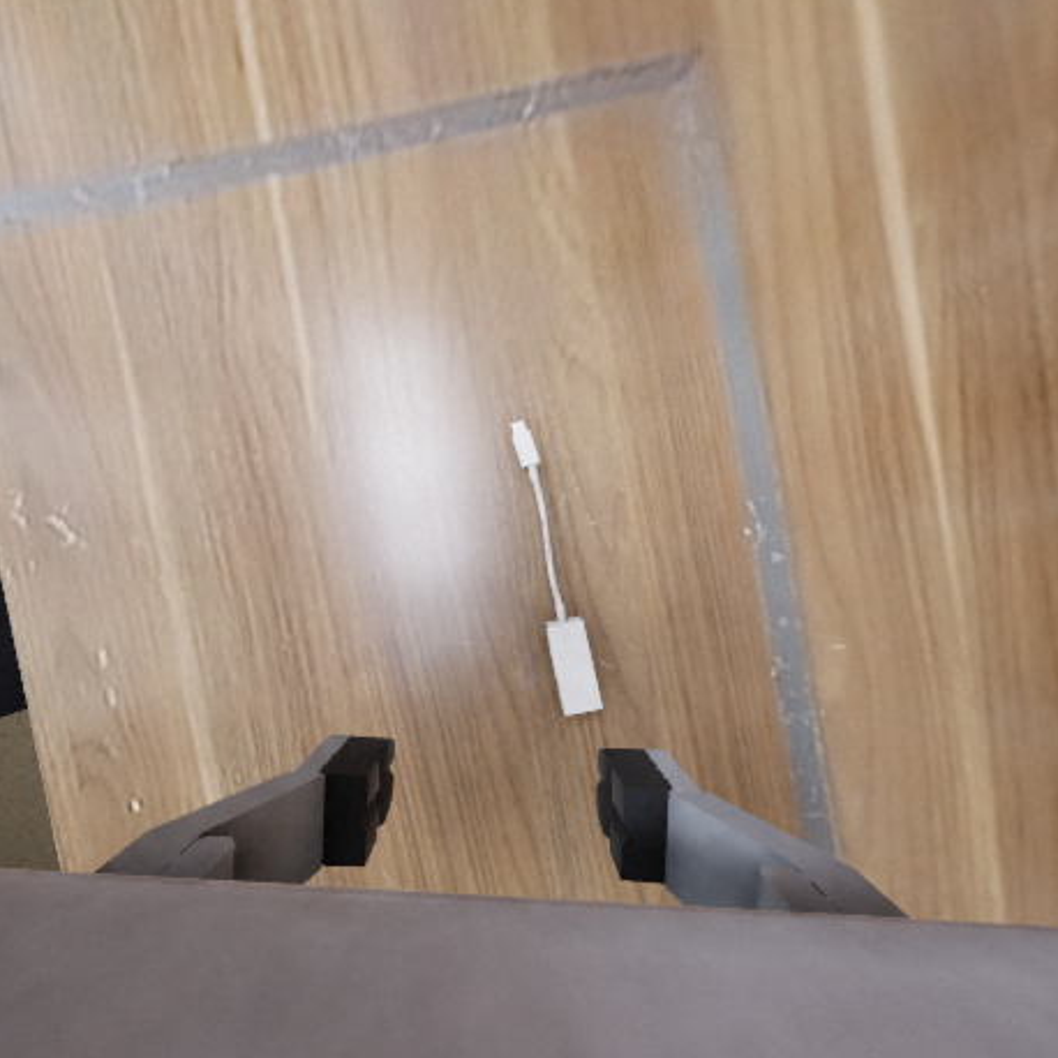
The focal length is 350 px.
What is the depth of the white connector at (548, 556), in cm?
19.5
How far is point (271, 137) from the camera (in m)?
0.203
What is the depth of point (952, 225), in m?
0.195
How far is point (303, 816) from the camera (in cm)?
6.3
